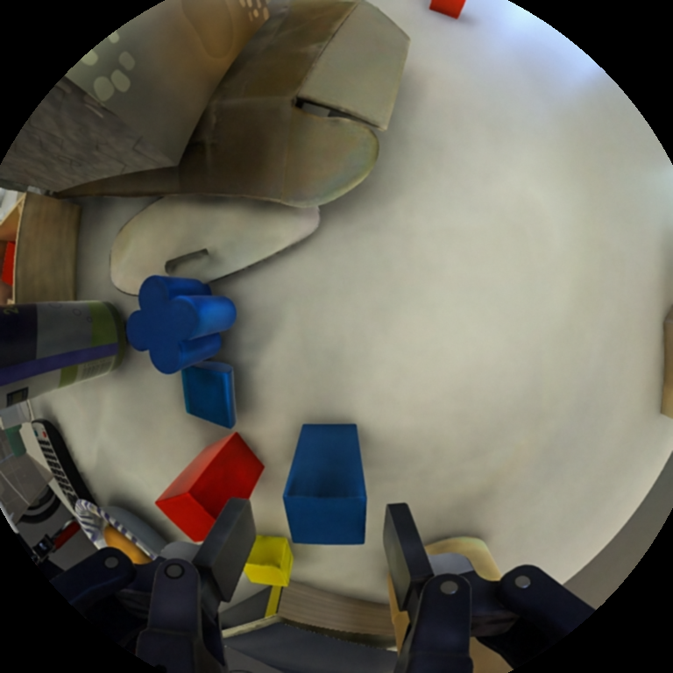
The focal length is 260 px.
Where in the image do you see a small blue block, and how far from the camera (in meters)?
(213, 407), 0.118 meters

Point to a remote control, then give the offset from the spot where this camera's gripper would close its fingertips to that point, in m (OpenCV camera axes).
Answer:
(68, 456), offset (-0.282, 0.059, 0.066)

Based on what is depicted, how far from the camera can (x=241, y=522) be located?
0.226 ft

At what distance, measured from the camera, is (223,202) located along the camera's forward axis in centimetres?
12.0

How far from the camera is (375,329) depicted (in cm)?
12.9

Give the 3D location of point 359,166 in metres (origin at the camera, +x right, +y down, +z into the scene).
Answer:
(0.010, -0.070, 0.091)

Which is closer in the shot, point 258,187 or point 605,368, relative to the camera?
point 258,187

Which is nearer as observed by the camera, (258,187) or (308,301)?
(258,187)

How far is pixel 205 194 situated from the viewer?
96 mm

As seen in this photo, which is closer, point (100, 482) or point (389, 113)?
point (389, 113)

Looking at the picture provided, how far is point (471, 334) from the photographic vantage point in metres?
0.128

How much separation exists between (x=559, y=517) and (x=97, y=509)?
43.7 cm

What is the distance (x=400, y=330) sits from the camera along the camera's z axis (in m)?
0.129

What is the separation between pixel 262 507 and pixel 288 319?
0.131 meters

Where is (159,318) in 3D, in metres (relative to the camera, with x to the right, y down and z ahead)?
(-0.074, -0.007, 0.091)

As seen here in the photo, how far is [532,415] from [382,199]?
0.164 metres

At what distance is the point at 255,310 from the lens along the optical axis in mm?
130

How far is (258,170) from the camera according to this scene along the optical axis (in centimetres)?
8.6

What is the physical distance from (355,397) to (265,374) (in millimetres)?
49

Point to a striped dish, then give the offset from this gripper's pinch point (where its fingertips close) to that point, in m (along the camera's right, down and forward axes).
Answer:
(131,526), offset (-0.176, 0.098, 0.051)

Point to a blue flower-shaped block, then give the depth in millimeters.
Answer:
[173, 334], 92 millimeters

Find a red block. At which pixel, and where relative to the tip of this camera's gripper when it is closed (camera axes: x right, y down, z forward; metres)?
(219, 478), offset (-0.048, -0.003, 0.018)
